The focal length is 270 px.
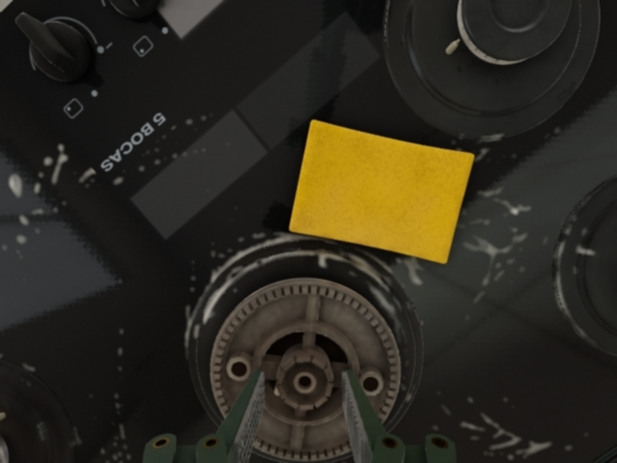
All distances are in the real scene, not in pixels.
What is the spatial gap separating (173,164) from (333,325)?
0.574 ft

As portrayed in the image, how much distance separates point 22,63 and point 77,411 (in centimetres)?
28.3

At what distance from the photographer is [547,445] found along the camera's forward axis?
0.227 meters

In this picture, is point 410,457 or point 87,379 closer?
point 410,457

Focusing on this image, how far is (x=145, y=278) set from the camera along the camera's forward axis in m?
0.216

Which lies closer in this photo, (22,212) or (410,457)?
(410,457)

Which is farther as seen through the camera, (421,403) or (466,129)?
(421,403)

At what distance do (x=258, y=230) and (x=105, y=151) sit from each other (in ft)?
0.438

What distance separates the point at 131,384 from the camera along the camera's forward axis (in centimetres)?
22.5

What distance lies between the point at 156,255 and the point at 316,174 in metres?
0.145

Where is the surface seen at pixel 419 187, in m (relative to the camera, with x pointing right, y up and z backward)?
(0.079, 0.031, -0.189)

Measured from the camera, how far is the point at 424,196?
0.189 meters

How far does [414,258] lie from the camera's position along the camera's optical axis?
0.699 ft

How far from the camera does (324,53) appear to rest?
7.86 inches

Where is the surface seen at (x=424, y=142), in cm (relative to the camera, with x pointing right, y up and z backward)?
(9.0, 6.9, -20.5)

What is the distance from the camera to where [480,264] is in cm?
21.3

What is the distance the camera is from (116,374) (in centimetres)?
22.4
